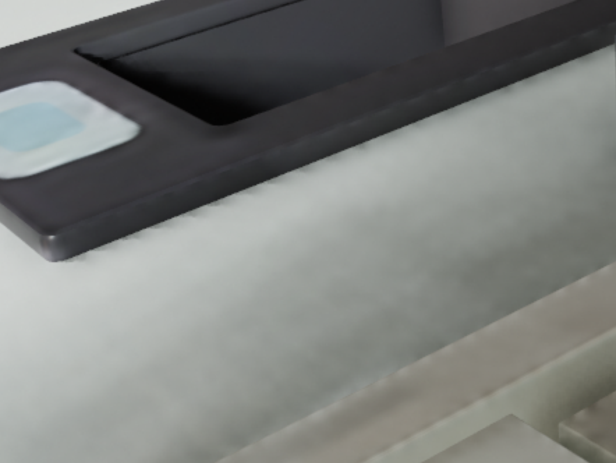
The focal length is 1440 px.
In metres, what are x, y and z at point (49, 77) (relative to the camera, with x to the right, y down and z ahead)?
(-0.060, -0.036, 0.341)

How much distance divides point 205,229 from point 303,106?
45mm

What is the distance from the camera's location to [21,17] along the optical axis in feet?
1.33

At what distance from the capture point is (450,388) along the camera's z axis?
0.21 meters

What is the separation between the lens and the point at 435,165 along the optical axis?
28.8cm

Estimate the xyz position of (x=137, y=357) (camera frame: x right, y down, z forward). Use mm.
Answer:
(-27, 20, 237)

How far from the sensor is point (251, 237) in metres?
0.27

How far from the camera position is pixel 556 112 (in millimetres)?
304

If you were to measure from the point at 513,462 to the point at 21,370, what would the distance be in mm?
84

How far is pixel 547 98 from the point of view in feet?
1.02

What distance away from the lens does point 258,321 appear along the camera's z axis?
0.24 metres

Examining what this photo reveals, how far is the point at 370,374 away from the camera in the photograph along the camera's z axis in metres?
0.22

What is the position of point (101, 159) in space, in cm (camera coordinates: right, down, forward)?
(-4.2, -1.5, 29.4)

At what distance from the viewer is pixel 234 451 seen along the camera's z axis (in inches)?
8.28
